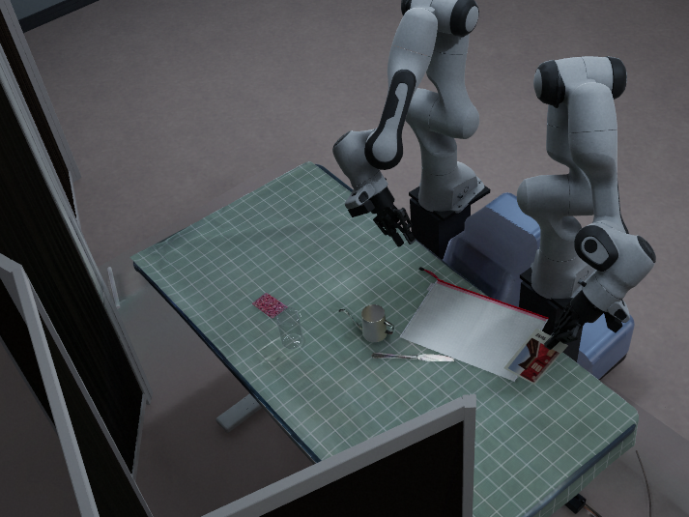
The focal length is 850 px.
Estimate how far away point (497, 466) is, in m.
2.080
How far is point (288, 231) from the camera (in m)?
2.701
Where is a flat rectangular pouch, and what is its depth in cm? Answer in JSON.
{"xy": [498, 326], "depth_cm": 238.0}
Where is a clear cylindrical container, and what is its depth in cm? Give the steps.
Location: (286, 330)
Edges: (286, 310), (293, 348)
Apparent span = √((293 - 286)² + (348 - 310)²) = 39 px
Actual span ≈ 11.2 cm
Distance = focal length · actual span / apparent span = 850 · 11.2 / 39 = 244.1 cm
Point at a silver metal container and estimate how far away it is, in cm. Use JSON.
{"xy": [369, 318], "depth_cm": 239.3}
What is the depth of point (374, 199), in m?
2.324
